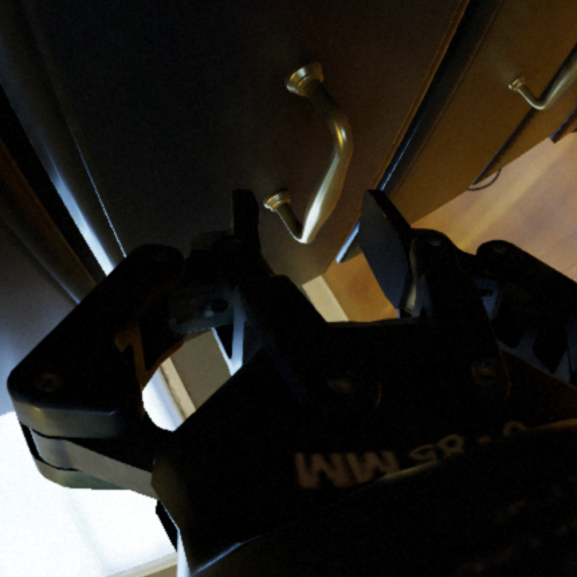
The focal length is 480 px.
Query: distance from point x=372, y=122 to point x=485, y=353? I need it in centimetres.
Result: 17.8 centimetres
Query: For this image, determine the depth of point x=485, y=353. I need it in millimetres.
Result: 86 millimetres
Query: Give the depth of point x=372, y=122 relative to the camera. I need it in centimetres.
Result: 23.5 centimetres
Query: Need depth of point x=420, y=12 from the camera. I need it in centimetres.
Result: 16.7 centimetres
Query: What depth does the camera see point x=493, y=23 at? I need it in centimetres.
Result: 20.9 centimetres
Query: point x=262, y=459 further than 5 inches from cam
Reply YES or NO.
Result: NO
